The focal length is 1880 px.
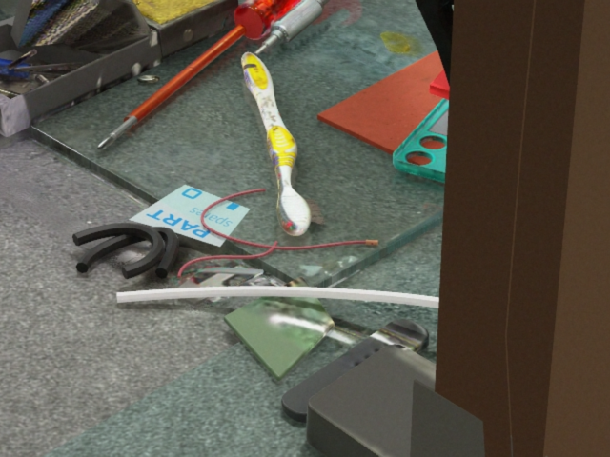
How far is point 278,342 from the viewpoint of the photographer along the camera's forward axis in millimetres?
794

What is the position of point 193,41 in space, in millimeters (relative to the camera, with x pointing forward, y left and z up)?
(1019, 61, 102)

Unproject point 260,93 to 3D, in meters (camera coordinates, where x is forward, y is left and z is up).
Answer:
(0.960, 0.023, 0.069)

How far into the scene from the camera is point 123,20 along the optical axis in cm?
98.3

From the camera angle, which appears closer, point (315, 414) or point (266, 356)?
point (315, 414)

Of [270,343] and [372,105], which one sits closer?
[270,343]

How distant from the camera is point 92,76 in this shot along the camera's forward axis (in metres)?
0.973

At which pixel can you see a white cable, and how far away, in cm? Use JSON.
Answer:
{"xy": [294, 292], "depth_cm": 81.5}

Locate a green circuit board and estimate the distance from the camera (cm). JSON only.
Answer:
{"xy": [278, 343], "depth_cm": 79.3}

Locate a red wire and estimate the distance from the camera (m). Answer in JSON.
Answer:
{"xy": [221, 256], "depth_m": 0.850}

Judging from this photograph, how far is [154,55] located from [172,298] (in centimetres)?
21.4

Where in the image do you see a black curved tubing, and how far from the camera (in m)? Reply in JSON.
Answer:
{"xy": [105, 248], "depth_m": 0.858}

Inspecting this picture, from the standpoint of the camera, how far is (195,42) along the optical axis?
40.18 inches

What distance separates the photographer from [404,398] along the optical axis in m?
0.736

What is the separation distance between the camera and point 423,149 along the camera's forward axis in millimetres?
921

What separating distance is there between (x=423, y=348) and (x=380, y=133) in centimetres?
17.7

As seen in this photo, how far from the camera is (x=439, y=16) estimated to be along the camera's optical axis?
34.28 inches

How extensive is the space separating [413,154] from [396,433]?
233 mm

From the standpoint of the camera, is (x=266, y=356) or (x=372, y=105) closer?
(x=266, y=356)

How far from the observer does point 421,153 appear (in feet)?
3.019

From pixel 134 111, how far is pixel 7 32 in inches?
4.09
